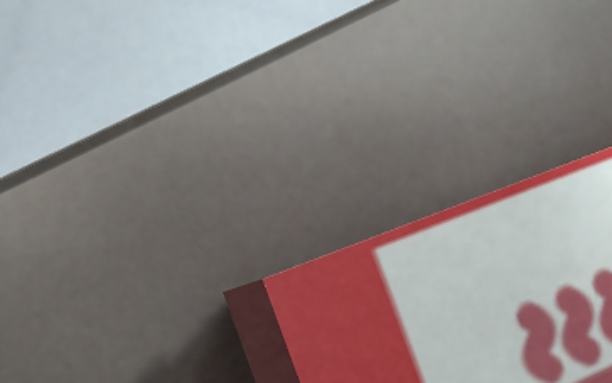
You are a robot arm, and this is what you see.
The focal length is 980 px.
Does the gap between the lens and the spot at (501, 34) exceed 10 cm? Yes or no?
yes
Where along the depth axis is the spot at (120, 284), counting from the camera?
20.9 cm
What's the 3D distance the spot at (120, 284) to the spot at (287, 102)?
5.5 cm
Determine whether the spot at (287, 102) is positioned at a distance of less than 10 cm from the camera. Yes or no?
no
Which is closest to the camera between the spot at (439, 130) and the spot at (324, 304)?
the spot at (324, 304)
